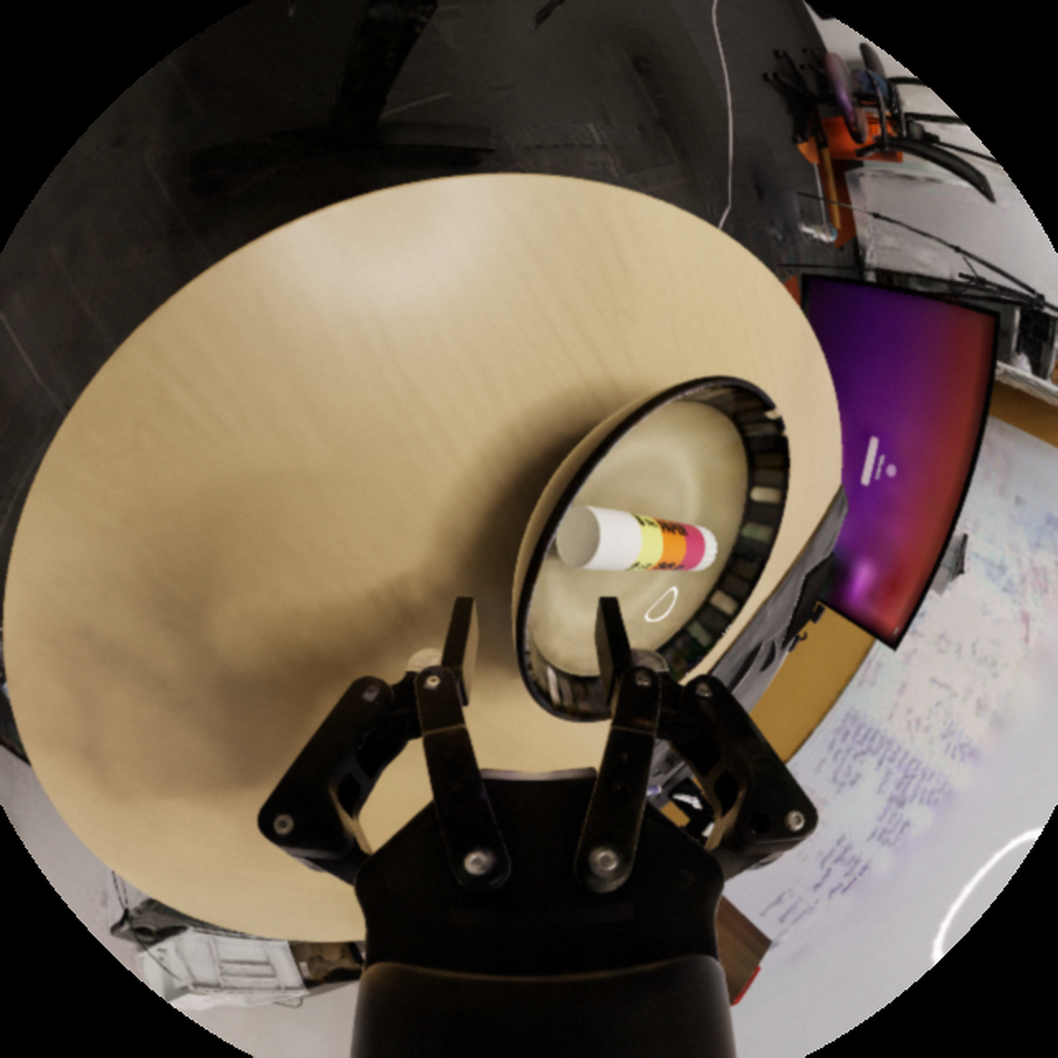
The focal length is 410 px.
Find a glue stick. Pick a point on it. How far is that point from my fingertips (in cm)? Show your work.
Where the fingertips would meet: pixel (536, 611), depth ~ 16.0 cm
Glue stick: pixel (695, 549), depth ~ 22.2 cm
Forward = object depth - fingertip depth = 22.2 - 16.0 = 6.2 cm
Right of the fingertips ~ 9.2 cm
Down from the fingertips ~ -2.1 cm
Straight-line distance = sqrt(forward**2 + right**2 + down**2) = sqrt(6.2**2 + 9.2**2 + (-2.1)**2) = 11.3 cm
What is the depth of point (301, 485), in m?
0.142
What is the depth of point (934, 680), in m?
0.918
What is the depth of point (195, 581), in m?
0.130
